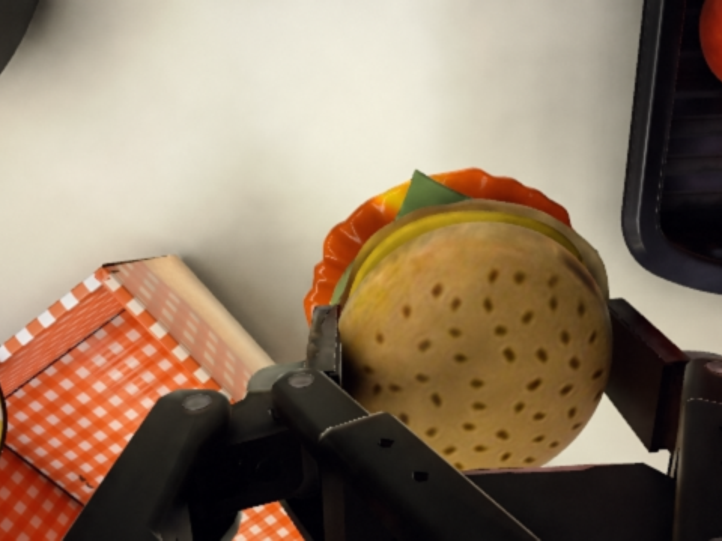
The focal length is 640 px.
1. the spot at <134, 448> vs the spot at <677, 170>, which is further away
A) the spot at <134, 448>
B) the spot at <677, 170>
B
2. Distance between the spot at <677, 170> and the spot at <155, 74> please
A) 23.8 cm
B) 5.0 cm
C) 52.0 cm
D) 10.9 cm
A
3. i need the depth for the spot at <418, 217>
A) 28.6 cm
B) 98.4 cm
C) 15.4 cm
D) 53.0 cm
C
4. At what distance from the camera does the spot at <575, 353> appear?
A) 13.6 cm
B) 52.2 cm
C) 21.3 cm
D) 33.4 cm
A
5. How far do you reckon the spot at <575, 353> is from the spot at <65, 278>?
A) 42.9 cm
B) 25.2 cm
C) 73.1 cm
B
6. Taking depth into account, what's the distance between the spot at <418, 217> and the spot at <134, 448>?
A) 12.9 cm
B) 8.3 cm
B
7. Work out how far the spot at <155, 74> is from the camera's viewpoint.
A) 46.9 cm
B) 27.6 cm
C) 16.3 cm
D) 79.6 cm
B
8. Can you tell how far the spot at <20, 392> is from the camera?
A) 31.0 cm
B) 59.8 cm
A
